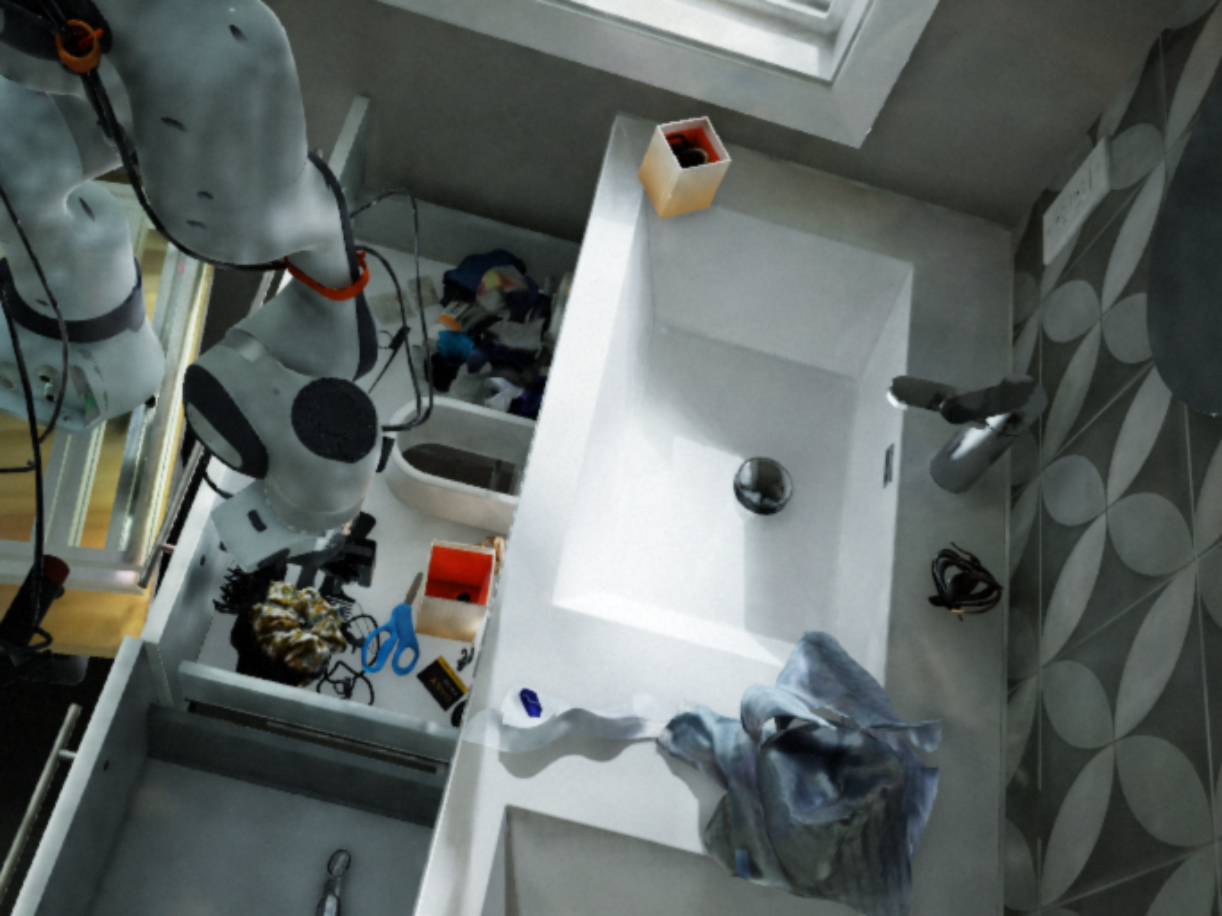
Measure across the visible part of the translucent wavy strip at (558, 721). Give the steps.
Physical size ≈ 16.8 cm
Opposite edges: (476, 715), (663, 729)
Size in pixels = √((663 − 476)² + (729 − 715)²) = 188 px
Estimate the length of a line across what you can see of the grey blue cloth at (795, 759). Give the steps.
Physical size ≈ 24.0 cm
Opposite edges: (667, 722), (933, 799)
Size in pixels = √((933 − 667)² + (799 − 722)²) = 277 px
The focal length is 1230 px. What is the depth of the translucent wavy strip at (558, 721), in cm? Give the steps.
Depth = focal length × physical size / size in pixels = 1230 × 16.8 / 188 = 109.9 cm
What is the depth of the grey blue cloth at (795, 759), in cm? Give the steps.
Depth = focal length × physical size / size in pixels = 1230 × 24.0 / 277 = 106.6 cm
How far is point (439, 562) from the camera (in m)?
1.385
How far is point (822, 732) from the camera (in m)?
1.030
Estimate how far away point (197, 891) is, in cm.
122.6
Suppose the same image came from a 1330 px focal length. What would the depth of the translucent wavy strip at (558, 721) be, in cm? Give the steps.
Depth = focal length × physical size / size in pixels = 1330 × 16.8 / 188 = 118.9 cm
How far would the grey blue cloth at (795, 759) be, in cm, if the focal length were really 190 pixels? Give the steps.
Depth = focal length × physical size / size in pixels = 190 × 24.0 / 277 = 16.5 cm
